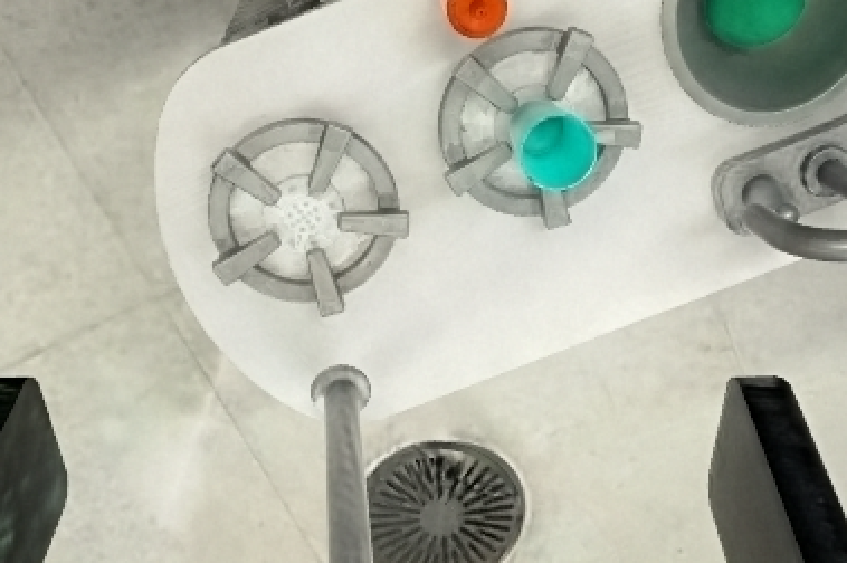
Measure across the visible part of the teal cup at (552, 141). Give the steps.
Real size ≈ 4.8 cm
Endpoints: (518, 159), (587, 125)
Apparent size = √((587 − 518)² + (159 − 125)²) = 77 px
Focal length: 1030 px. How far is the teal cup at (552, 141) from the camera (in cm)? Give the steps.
Distance = focal length × real size ÷ apparent size = 1030 × 4.8 ÷ 77 = 64.2 cm
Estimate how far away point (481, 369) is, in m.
0.785
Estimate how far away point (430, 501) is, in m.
1.356
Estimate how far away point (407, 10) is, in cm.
68.1
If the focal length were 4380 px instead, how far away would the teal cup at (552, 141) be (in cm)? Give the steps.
Distance = focal length × real size ÷ apparent size = 4380 × 4.8 ÷ 77 = 273.0 cm
